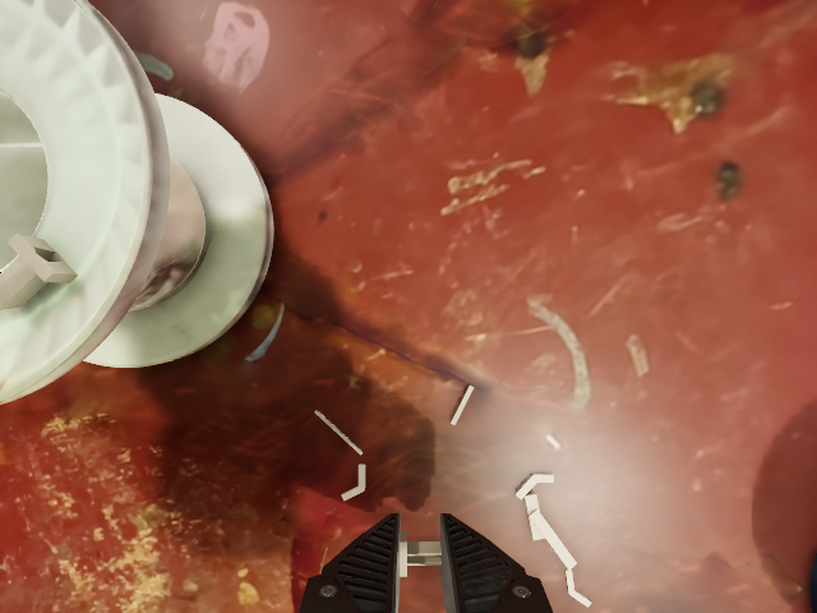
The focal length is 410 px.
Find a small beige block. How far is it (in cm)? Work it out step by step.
Location: (31, 279)
Opposite edges: (12, 237), (38, 290)
Size in pixels = √((38 − 12)² + (290 − 237)²) = 59 px
Real size ≈ 1.6 cm
Distance = focal length × real size / size in pixels = 410 × 1.6 / 59 = 11.1 cm
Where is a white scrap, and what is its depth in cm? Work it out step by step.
Location: (539, 524)
Opposite edges: (532, 511), (572, 566)
Size in pixels = √((572 − 532)² + (566 − 511)²) = 68 px
Real size ≈ 3.6 cm
Distance = focal length × real size / size in pixels = 410 × 3.6 / 68 = 21.7 cm
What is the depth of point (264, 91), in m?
0.208
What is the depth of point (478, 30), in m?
0.208
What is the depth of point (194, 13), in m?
0.208
